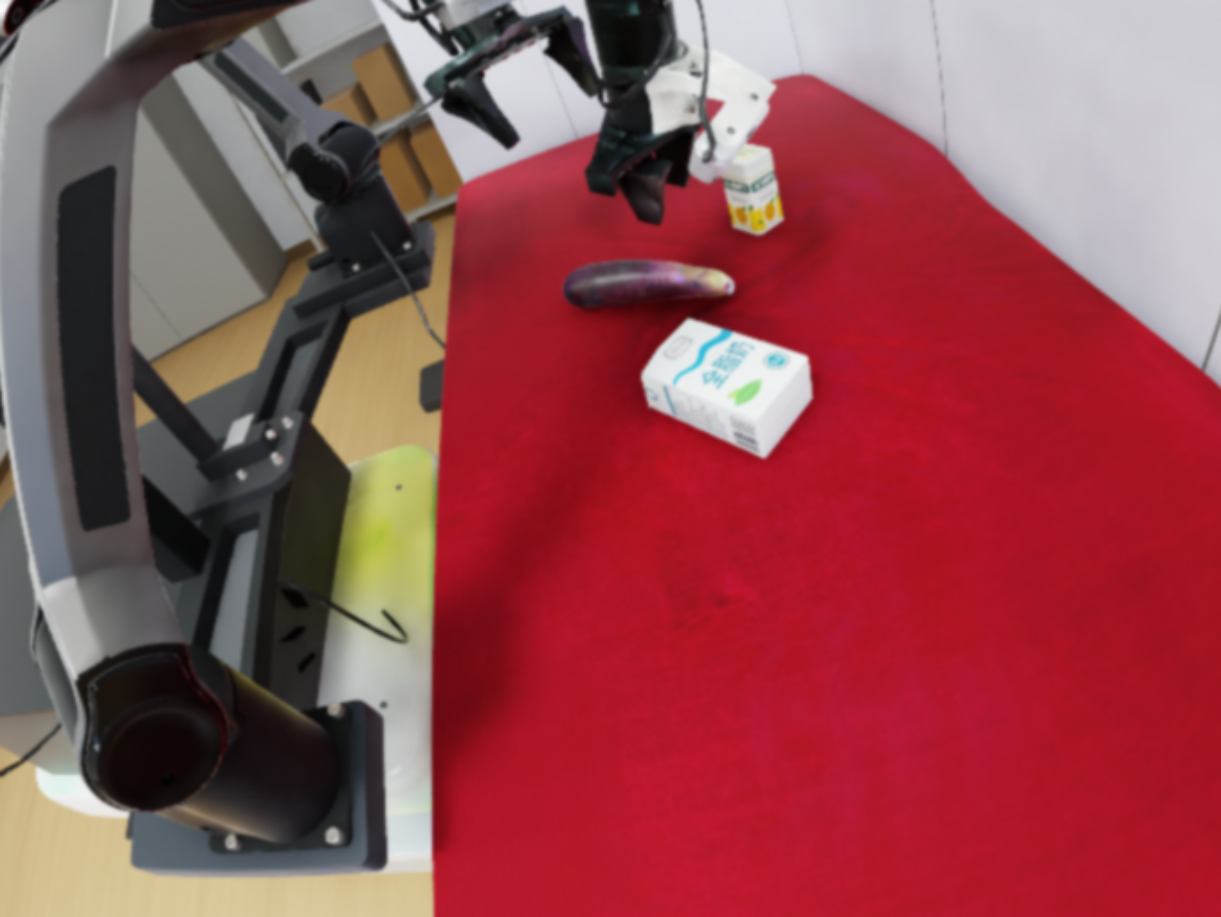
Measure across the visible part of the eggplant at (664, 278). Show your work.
Real size ~ 14.9 cm
Edges: (561, 289), (723, 272)
Apparent size = sqrt((723 - 561)**2 + (289 - 272)**2) = 163 px
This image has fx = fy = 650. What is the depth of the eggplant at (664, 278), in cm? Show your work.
Distance = focal length * real size / apparent size = 650 * 14.9 / 163 = 59.4 cm
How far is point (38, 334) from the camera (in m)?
0.153
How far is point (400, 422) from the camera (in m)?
1.936
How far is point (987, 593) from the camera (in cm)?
29.9
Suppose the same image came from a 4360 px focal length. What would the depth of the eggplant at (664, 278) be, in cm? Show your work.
Distance = focal length * real size / apparent size = 4360 * 14.9 / 163 = 398.6 cm
